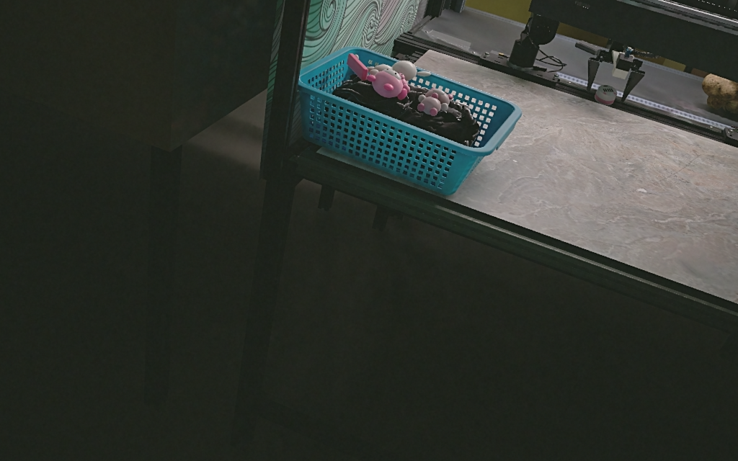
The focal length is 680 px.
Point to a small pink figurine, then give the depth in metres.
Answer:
(390, 86), 1.100 metres

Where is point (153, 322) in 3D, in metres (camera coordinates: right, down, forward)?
(-0.457, 0.195, 1.439)

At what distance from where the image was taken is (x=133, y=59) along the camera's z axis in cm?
111.2

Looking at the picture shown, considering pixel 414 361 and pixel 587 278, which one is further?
pixel 414 361

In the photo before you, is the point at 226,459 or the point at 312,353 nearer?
the point at 226,459

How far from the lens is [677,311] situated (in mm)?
1038

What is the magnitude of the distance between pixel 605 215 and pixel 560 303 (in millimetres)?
1130

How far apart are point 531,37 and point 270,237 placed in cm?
84.3

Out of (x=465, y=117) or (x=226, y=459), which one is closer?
(x=465, y=117)

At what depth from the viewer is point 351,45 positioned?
1406mm

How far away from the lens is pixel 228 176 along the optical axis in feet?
8.096

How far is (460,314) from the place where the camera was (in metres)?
2.084

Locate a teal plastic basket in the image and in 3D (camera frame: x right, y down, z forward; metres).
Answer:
(505,111), at (0.245, -0.214, 1.217)

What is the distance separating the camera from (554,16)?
92.5 cm

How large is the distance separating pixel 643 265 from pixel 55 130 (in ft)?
7.129

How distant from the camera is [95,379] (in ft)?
5.256

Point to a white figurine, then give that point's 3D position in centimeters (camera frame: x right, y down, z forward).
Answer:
(406,70), at (6.6, -28.1, 119.1)

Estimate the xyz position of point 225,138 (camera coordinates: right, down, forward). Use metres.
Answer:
(-0.570, -0.366, 2.699)

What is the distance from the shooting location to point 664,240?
3.707ft

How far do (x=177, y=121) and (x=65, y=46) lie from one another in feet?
0.731
